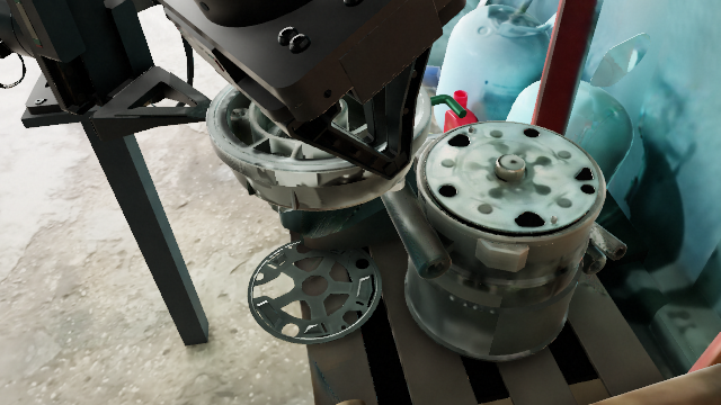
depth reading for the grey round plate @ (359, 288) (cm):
41
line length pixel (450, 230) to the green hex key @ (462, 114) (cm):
18
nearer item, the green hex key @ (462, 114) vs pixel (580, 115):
green hex key @ (462, 114)
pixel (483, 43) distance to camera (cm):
118
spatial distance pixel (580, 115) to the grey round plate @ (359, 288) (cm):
72
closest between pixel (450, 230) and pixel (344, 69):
pixel (344, 69)
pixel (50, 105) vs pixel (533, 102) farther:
pixel (533, 102)
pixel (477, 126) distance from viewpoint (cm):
36
